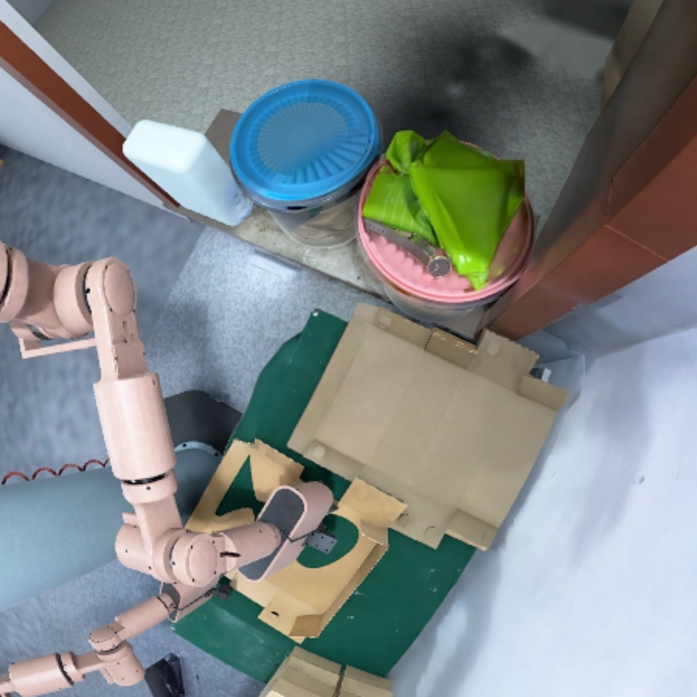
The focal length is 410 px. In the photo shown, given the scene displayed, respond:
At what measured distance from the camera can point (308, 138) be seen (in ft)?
2.150

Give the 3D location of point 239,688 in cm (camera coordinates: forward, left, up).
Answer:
(98.8, 30.5, -112.6)

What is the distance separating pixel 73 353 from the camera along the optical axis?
1.159m

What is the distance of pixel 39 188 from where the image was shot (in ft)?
4.150

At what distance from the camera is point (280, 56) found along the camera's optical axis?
100.2 cm

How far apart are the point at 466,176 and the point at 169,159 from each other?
1.737 feet

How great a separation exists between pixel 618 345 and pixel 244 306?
2.992 ft

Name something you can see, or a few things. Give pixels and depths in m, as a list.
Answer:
- green plastic bag (450, 174): 0.580 m
- unfolded brown cardboard box (311, 595): 0.738 m
- clear plastic bucket (440, 315): 0.762 m

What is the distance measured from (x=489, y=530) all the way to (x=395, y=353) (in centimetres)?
38.2

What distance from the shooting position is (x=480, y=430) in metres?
0.733

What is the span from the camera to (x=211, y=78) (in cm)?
102.2

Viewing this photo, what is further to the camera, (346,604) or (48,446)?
(48,446)

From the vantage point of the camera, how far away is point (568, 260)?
34.6cm

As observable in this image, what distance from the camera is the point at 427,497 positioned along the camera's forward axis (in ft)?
2.404

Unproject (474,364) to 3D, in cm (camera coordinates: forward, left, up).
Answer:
(73.5, -23.2, -3.2)

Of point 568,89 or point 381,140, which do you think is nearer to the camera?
point 381,140

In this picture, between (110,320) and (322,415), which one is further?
(322,415)

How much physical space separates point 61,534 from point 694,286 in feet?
2.685
